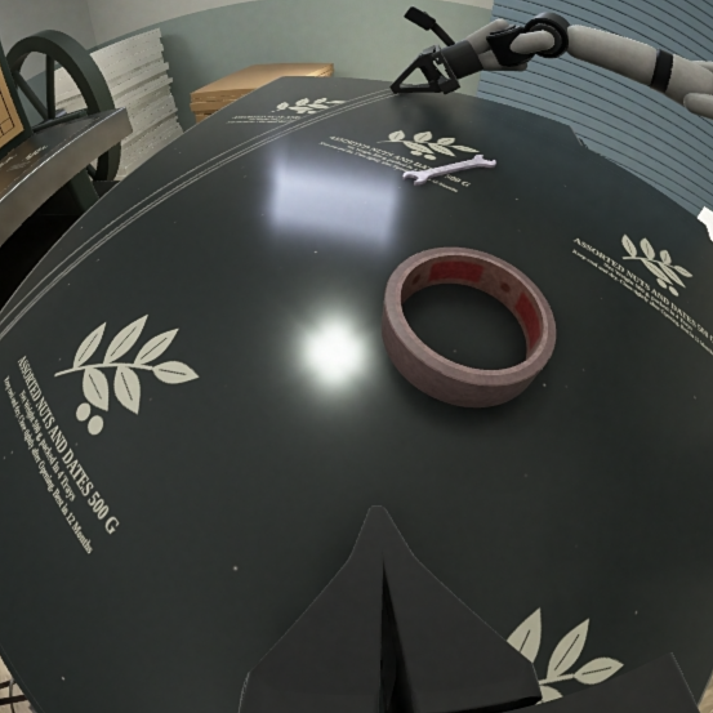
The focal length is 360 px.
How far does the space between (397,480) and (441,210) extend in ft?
0.696

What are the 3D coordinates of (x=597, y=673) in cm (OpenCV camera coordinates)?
(11.4, 14.9, 9.4)

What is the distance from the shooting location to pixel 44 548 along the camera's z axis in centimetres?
12.2

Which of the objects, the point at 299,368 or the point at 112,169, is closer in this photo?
the point at 299,368

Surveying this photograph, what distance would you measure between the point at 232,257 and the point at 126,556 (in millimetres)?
195

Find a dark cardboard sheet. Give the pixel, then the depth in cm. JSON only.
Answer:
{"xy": [71, 261], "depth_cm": 24.7}

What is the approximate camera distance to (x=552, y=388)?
0.181 m

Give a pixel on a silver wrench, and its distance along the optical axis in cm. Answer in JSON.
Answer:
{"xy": [420, 175], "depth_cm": 29.1}

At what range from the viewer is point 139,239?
0.823 feet

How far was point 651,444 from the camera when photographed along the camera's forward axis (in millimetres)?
160

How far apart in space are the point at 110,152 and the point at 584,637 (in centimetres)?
186.5

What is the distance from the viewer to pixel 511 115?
453 mm

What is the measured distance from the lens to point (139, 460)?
0.154 meters

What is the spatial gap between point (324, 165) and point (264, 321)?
19.2 cm

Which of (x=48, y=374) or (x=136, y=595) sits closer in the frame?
(x=136, y=595)

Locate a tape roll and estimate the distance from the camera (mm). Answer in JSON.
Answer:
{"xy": [448, 268], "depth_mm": 210}

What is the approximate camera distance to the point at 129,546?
5.13 inches

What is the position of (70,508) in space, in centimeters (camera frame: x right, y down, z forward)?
(-15.2, 7.8, 13.6)

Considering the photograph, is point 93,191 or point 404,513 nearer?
point 404,513

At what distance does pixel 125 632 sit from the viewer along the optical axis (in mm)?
106
